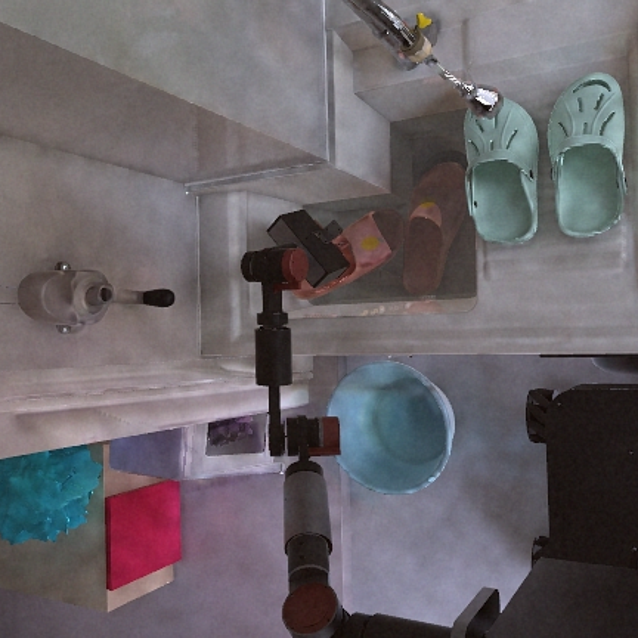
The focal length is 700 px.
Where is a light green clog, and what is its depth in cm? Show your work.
Position in the image: (600, 169)
Endpoints: (583, 75), (590, 236)
Span in the image = √((590 − 583)² + (236 − 75)²) = 161 px
Physical span ≈ 23.4 cm
Depth = focal length × physical span / span in the image = 700 × 23.4 / 161 = 101.7 cm
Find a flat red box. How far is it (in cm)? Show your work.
Position in the image: (151, 541)
Endpoints: (141, 487), (143, 575)
Span in the image = √((143 − 141)² + (575 − 487)²) = 88 px
Physical span ≈ 30.1 cm
Depth = focal length × physical span / span in the image = 700 × 30.1 / 88 = 239.4 cm
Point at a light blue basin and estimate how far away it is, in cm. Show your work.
Position in the image: (374, 440)
Endpoints: (329, 398), (448, 457)
Span in the image = √((448 − 329)² + (457 − 398)²) = 133 px
Physical span ≈ 38.6 cm
Depth = focal length × physical span / span in the image = 700 × 38.6 / 133 = 203.2 cm
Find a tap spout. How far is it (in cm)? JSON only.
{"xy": [415, 46], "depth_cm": 85.5}
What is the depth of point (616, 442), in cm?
161.7
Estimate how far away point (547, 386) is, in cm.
199.1
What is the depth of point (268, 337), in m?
1.107
